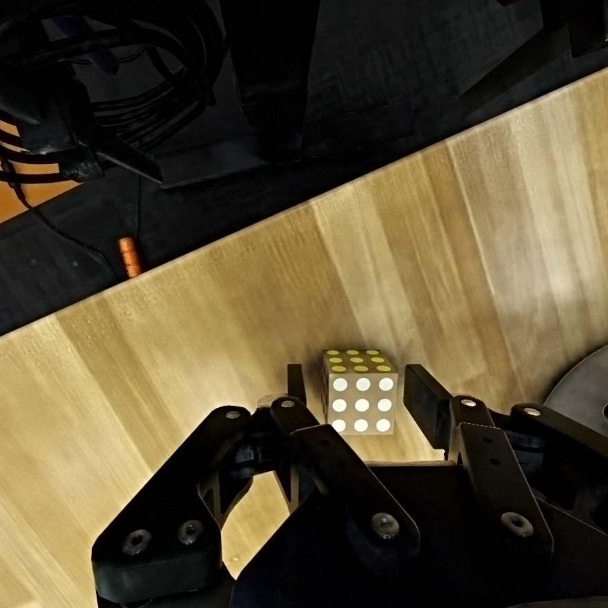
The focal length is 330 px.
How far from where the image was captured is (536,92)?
2.746 feet

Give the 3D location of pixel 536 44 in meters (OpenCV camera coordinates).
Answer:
(0.142, -0.159, 0.212)

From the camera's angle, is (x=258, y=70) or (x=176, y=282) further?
(x=258, y=70)

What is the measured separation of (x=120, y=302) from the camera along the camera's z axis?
0.522ft

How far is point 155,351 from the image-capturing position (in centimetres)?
16.5

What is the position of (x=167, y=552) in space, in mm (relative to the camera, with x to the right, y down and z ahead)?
(-26, 46, 61)

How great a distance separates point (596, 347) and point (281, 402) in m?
0.170

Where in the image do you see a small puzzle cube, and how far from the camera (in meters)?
(367,406), 0.144 meters

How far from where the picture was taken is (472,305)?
16.8 cm

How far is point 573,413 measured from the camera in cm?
16.0

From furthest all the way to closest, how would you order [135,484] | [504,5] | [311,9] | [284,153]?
[284,153] > [311,9] > [504,5] > [135,484]

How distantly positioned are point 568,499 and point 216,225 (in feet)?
2.832

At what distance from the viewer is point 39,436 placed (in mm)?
172

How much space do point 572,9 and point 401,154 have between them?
72.6cm

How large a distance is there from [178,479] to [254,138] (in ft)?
2.642

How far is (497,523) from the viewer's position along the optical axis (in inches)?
2.54

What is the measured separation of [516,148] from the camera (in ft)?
0.502

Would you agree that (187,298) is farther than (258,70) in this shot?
No
